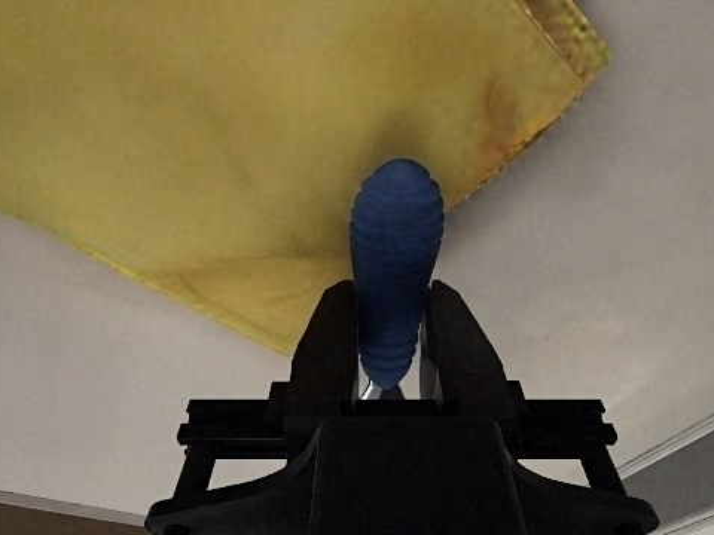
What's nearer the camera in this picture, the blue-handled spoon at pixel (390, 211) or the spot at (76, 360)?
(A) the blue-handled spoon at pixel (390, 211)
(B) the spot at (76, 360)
(A)
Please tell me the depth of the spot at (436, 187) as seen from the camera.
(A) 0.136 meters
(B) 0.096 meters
(B)
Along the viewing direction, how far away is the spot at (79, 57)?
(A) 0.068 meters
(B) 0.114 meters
(B)
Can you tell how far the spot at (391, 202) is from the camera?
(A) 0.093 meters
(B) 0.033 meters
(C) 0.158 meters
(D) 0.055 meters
(A)
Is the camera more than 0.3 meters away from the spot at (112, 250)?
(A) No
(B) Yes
(A)
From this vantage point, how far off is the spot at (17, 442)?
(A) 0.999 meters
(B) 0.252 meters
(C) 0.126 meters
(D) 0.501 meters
(B)
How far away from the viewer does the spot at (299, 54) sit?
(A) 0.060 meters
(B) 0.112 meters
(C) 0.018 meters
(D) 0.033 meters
(B)
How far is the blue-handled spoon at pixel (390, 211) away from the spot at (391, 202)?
0.003 meters.
